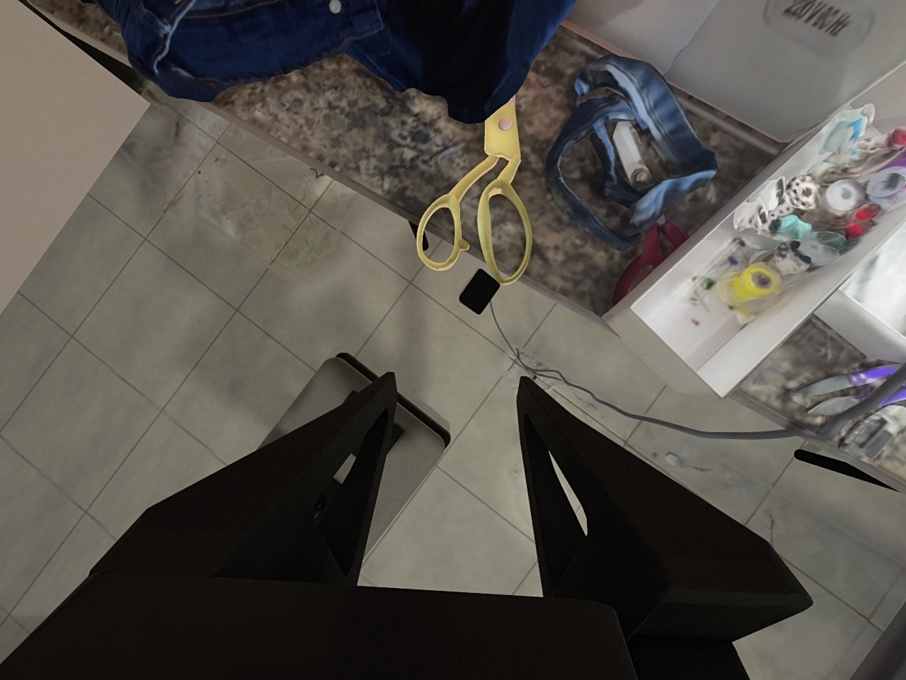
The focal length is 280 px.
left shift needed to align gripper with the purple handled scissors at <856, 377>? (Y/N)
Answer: N
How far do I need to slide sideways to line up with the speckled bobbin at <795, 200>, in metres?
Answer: Right 0.22 metres
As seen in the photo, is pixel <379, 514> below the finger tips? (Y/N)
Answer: Y
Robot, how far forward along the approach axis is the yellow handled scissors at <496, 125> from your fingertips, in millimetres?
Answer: Approx. 178 millimetres
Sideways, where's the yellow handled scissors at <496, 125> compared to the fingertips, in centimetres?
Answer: Right 2 centimetres
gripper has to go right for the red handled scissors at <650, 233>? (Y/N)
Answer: Y
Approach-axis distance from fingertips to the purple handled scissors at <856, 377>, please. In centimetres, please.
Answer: Approx. 8 centimetres
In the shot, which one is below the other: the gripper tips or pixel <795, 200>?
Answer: The gripper tips
